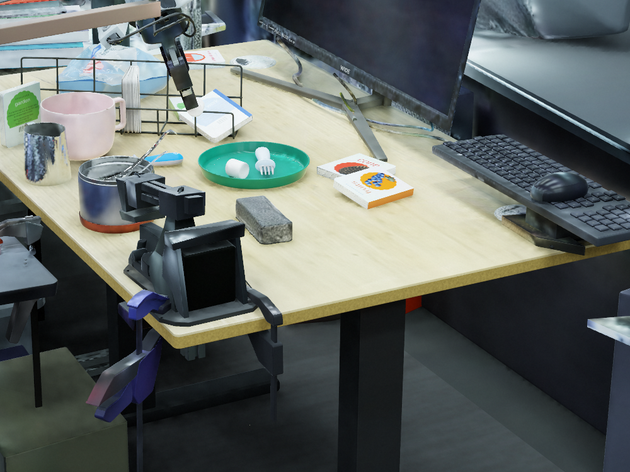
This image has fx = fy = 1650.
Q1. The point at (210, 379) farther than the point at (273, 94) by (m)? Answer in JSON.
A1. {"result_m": 0.54}

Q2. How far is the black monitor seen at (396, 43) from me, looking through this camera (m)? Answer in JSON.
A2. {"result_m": 2.87}

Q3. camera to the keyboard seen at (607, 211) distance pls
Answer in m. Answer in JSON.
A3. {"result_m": 2.39}

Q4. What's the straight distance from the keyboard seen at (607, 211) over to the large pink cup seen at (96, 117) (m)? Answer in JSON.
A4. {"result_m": 0.87}

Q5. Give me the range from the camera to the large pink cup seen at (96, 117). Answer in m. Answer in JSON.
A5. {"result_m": 2.73}

